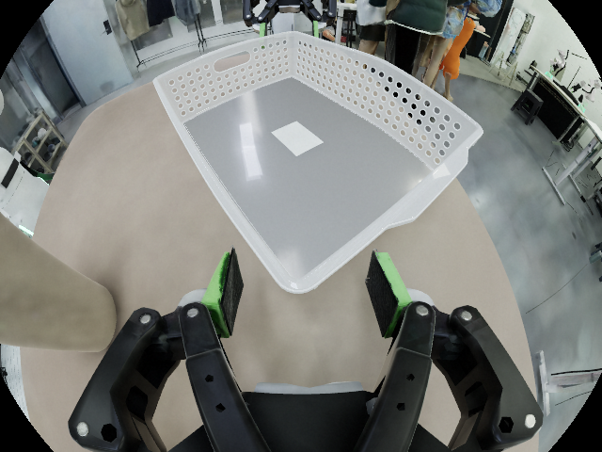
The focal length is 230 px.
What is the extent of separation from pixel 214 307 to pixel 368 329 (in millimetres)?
115

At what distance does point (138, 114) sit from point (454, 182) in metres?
0.472

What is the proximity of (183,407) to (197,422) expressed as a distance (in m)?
0.015

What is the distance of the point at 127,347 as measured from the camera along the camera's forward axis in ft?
0.175

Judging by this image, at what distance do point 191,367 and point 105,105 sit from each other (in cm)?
58.2

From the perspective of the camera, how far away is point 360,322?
152 mm

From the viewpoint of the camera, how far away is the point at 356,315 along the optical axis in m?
0.154

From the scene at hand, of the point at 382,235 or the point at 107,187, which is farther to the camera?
the point at 107,187

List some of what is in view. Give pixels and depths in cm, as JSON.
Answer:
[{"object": "white plastic basket", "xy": [292, 162], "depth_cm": 21.8}]

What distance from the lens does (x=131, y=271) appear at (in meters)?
0.167

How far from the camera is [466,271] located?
166 millimetres

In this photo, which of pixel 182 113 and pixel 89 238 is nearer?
pixel 89 238

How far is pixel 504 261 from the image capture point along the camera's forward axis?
107.7 centimetres

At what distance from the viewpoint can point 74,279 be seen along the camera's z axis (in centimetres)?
10.9

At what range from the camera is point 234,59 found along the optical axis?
0.366 m

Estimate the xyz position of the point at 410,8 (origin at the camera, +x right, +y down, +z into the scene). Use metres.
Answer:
(0.586, -1.159, 0.740)

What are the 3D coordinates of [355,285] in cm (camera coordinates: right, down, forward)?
(4.0, 4.4, 16.5)

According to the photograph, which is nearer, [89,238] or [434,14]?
[89,238]
